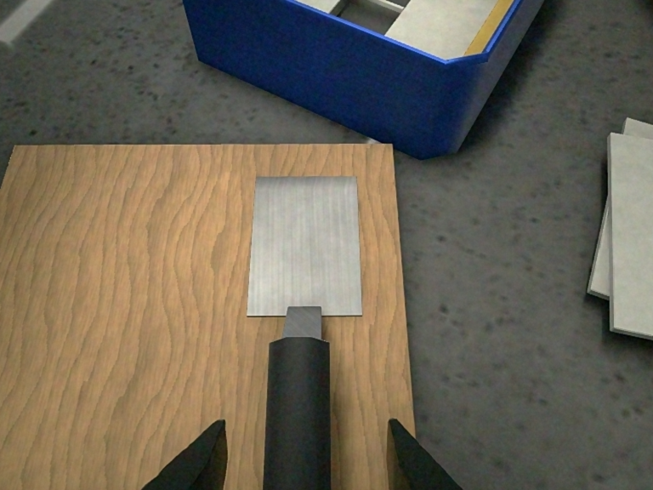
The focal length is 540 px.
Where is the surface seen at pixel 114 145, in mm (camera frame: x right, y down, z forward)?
(-74, -35, 189)

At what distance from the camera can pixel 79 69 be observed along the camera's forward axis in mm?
217

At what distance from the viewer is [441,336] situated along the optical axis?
0.166 meters

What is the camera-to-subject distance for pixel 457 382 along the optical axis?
0.523 ft

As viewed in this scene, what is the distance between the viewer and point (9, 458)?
141 millimetres

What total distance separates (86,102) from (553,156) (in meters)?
0.177

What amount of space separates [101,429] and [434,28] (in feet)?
0.600

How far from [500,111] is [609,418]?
11.5 centimetres

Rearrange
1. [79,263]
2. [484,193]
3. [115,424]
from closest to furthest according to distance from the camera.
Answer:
[115,424], [79,263], [484,193]

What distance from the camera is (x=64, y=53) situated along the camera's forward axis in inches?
8.71

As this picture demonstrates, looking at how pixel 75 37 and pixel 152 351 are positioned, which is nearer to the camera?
pixel 152 351

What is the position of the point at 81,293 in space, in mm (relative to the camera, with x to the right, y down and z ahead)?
(-74, 14, 163)

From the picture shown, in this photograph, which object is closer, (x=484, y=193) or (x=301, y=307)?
(x=301, y=307)

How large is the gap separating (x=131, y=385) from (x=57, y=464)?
2.6 centimetres

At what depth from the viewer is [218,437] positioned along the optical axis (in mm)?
99

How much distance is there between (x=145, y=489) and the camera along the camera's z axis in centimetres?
8.3

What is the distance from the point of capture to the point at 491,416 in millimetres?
155
